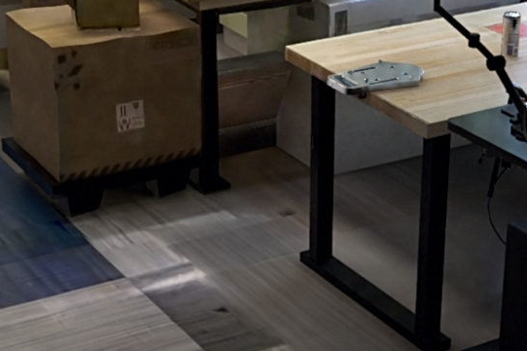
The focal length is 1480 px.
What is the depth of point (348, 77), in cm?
419.4
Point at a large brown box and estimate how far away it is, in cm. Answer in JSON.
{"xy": [62, 82], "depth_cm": 489.5}
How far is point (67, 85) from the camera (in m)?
4.906
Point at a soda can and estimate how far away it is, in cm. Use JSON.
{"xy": [508, 33], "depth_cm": 438.8}
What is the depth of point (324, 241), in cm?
472.0
